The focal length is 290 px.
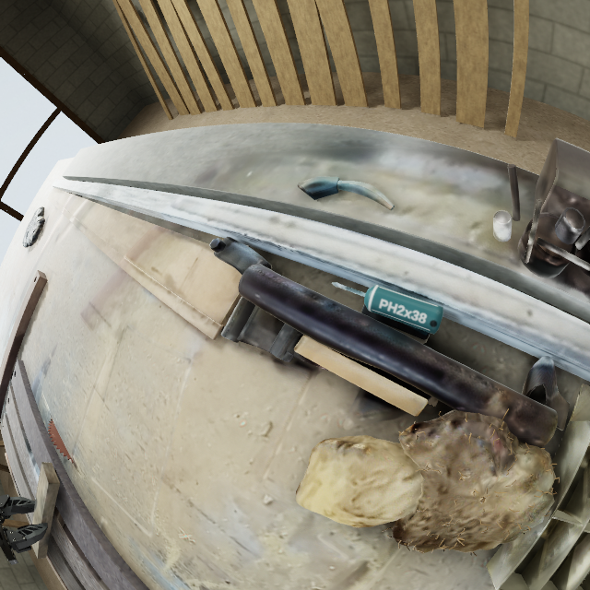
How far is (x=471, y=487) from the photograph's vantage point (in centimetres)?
11.9

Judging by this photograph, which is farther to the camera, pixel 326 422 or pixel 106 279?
pixel 106 279

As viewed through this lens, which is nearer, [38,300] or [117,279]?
[117,279]

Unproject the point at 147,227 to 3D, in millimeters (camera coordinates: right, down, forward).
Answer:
(-224, -103, 395)

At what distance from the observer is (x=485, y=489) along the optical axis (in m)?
0.118

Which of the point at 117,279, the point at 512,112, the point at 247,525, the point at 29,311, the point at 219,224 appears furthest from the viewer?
the point at 512,112

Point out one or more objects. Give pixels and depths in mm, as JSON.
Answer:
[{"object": "long tan moulding", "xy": [178, 257], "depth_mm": 339}, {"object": "wooden slat", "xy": [47, 494], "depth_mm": 255}, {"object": "long whitish strip", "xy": [461, 300], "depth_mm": 182}, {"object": "grey plank", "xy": [79, 514], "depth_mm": 250}]

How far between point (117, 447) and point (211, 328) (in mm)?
214

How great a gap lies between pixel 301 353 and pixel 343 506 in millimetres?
120

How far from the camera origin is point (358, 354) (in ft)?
0.643

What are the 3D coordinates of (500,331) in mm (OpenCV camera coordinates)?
(145, 26, 169)

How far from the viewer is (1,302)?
2.579 ft

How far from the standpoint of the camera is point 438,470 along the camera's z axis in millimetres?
135

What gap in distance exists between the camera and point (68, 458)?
1.014 feet

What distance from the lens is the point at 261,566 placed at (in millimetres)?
182

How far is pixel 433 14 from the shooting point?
0.739m

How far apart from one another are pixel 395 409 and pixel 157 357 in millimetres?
260

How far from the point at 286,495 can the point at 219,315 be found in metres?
0.180
